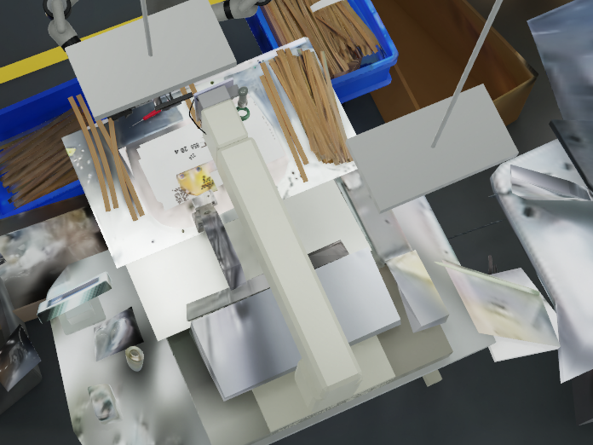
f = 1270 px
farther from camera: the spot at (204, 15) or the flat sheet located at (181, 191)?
The flat sheet located at (181, 191)

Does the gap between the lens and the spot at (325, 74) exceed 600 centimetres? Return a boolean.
False

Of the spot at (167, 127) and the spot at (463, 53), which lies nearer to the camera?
The spot at (167, 127)

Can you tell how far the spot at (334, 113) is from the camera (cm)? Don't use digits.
Four hundred forty-three centimetres

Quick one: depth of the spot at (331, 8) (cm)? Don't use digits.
Four hundred eighty-eight centimetres

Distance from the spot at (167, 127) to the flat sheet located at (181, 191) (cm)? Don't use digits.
Twenty-four centimetres

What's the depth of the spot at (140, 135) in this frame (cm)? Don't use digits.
Four hundred thirty-eight centimetres

